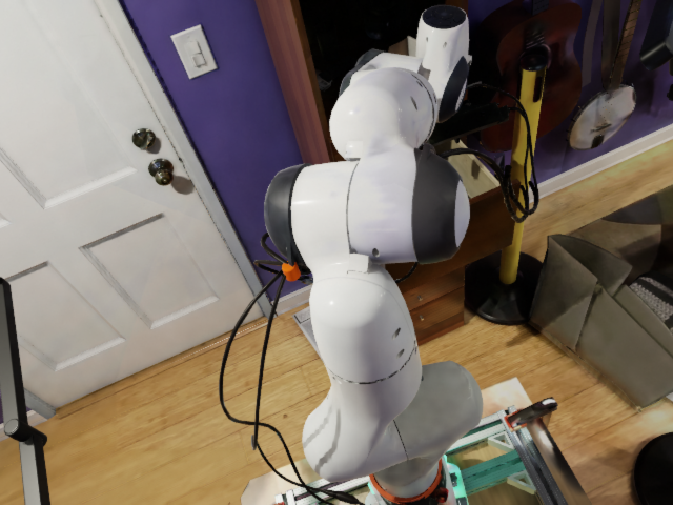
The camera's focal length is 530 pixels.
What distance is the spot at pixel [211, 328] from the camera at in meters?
2.19 m
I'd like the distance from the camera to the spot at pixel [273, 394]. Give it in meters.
2.05 m
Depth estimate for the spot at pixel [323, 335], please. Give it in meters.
0.54 m
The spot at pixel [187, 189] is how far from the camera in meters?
1.66 m
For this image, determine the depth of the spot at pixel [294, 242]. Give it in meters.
0.56 m
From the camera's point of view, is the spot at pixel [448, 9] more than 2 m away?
No
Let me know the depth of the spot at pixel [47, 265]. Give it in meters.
1.67 m
